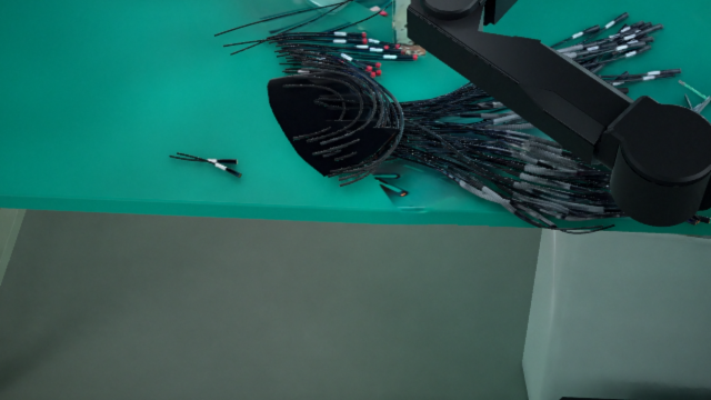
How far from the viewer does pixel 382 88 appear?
2.136 m

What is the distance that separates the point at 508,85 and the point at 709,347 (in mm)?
830

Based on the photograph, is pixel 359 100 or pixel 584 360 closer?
pixel 359 100

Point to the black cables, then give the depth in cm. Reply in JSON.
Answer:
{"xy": [383, 48], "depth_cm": 225.3}

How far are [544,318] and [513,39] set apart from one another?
820mm

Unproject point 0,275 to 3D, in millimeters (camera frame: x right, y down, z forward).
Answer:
(-705, 149, 2669)

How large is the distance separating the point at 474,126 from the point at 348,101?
0.202m

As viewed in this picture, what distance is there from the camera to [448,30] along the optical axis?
70.14 inches

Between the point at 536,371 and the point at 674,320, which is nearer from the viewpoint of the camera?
the point at 674,320

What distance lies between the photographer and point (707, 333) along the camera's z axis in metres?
2.318

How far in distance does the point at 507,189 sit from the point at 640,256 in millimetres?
342

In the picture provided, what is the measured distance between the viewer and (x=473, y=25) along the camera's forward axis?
5.856ft

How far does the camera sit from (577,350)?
2.413 m

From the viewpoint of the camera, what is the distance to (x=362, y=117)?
2094 mm

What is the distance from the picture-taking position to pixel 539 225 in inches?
77.53

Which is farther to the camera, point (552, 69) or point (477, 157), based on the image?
point (477, 157)

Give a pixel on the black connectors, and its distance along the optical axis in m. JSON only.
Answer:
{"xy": [222, 160], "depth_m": 2.055}

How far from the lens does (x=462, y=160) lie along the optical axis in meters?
2.047

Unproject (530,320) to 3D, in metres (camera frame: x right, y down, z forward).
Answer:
(0.340, 0.234, 2.607)
